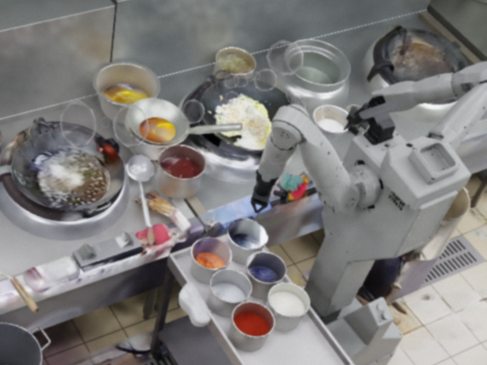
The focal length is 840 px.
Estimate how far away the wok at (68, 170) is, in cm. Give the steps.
True size ≈ 45.1 cm
Endpoints: (13, 155), (121, 185)
Size in the image = √((121 - 13)² + (185 - 155)²) = 112 px
Depth = focal length · true size / size in the image = 840 · 45.1 / 112 = 338.2 cm
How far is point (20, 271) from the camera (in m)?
3.22
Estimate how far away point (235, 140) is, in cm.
365.5
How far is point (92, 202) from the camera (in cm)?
331.1
